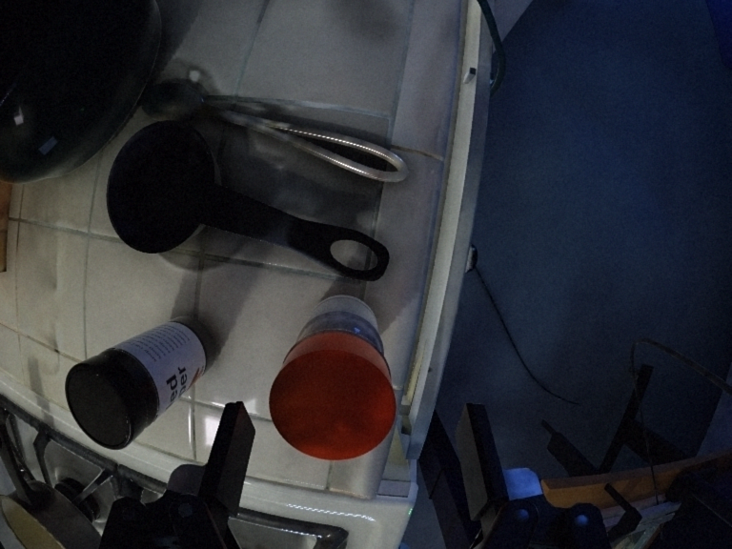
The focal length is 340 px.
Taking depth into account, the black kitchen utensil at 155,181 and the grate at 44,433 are 12.3 inches apart.
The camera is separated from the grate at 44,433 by 8.8 inches.
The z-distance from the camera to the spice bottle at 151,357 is 5.7 inches.
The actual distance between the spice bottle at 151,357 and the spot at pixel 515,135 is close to 51.0 inches.
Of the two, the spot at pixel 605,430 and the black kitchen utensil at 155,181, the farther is the spot at pixel 605,430.
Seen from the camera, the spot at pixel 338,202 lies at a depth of 8.4 inches.
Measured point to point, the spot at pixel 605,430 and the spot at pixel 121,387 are 72.8 inches apart.
